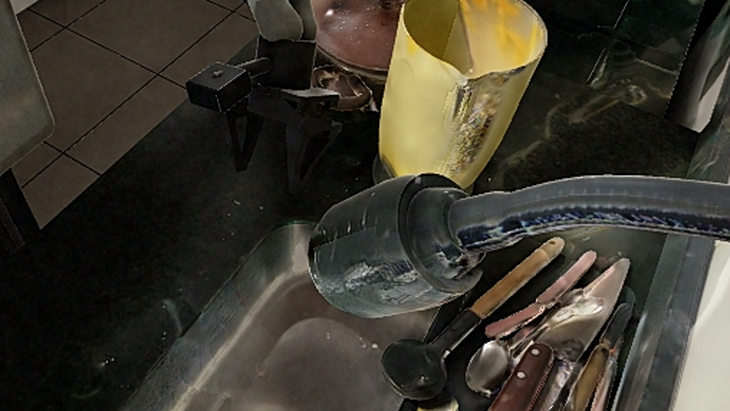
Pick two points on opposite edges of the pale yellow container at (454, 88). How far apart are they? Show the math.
Physical size ≈ 12.5 cm
Endpoints: (388, 75), (518, 102)
Apparent size = √((518 − 388)² + (102 − 75)²) = 133 px
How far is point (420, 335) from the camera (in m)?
0.707
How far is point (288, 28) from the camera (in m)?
0.555
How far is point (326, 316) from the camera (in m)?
0.735
